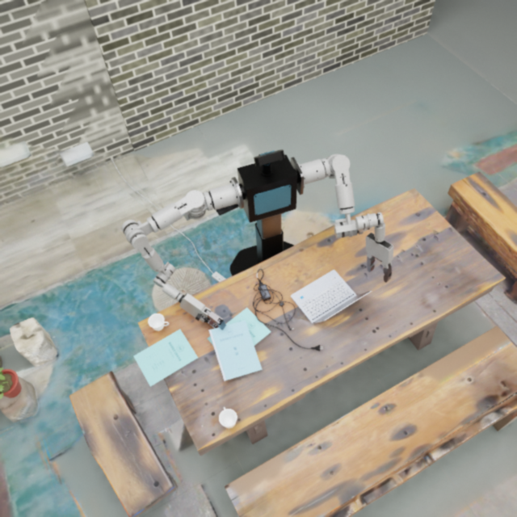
How wide is the light teal booklet @ (154, 363)? Answer in a sentence.
=> My estimate is 0.29 m.
The bench @ (369, 448) — depth? Tell me briefly.
=> Close to 2.85 m.
How wide is the light blue booklet @ (226, 347)? Tell me briefly.
=> Something like 0.21 m.
